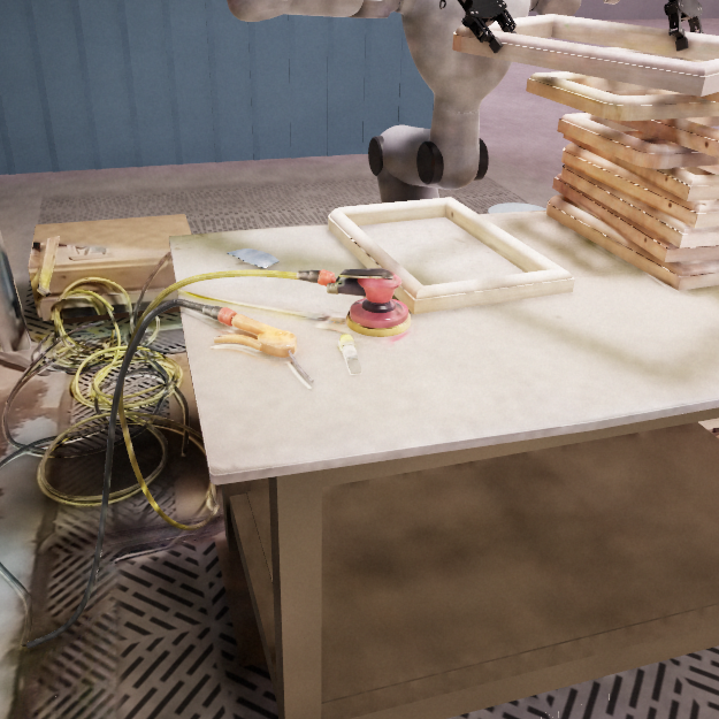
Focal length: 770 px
what is distance of pixel (360,718) to the camera
[A] 1.29 meters
[B] 0.73 meters
A
please estimate depth for the orange air blow gun at pixel (274,344)
[A] 4.58 meters
[B] 0.57 meters
[C] 1.15 meters
[D] 2.29 meters
C
What's the 3D distance the orange air blow gun at pixel (274,344) to pixel (679,33)?
[A] 0.88 meters
[B] 0.44 meters
[C] 1.77 meters
A
Is pixel (644,494) nearer the camera than the black air hose at pixel (107,480), or is it the reverse?
[A] pixel (644,494)
[B] the black air hose at pixel (107,480)
B
